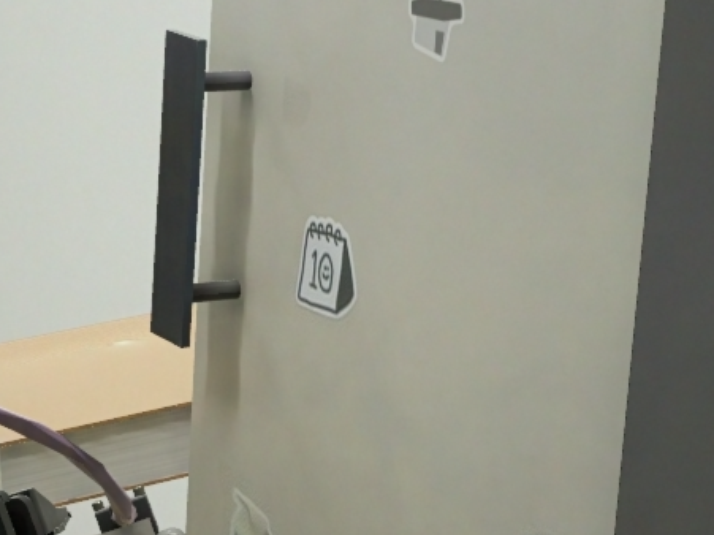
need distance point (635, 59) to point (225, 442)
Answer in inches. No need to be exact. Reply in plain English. It comes to 14 inches.
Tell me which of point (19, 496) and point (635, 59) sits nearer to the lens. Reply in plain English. It's point (635, 59).
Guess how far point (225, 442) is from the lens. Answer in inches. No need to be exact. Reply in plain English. 49 inches.
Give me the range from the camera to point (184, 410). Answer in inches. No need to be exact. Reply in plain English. Roughly 53 inches from the viewpoint.
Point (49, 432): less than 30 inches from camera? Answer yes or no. No
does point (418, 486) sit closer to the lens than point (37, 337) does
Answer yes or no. Yes
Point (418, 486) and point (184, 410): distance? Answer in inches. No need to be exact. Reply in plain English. Roughly 10 inches in a straight line.
